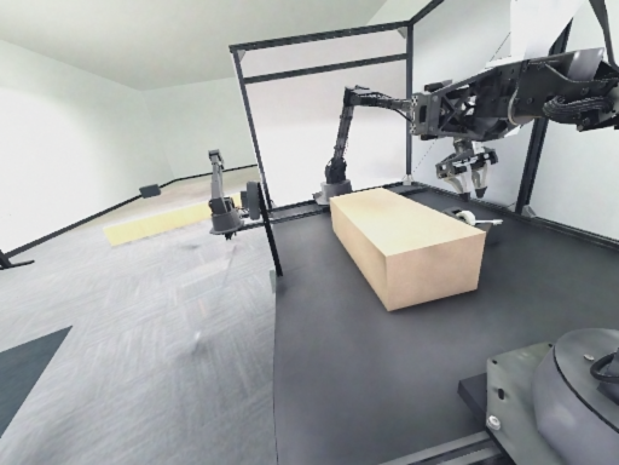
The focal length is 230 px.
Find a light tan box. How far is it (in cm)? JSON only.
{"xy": [420, 247], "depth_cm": 39.3}
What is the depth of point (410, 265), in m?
0.403
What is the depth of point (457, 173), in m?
0.552
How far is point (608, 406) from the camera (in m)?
0.168
